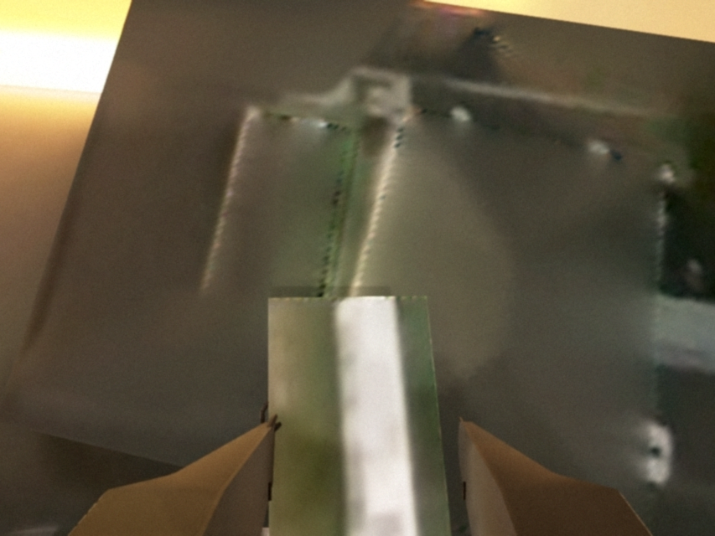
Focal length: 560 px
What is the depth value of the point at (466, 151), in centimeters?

14.5 cm

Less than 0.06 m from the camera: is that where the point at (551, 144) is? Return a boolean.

false

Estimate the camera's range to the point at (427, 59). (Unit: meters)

0.154 m

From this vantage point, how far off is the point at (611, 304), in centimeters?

13.1 cm

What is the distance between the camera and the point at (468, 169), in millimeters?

144 mm

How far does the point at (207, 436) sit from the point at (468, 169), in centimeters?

9.0 cm

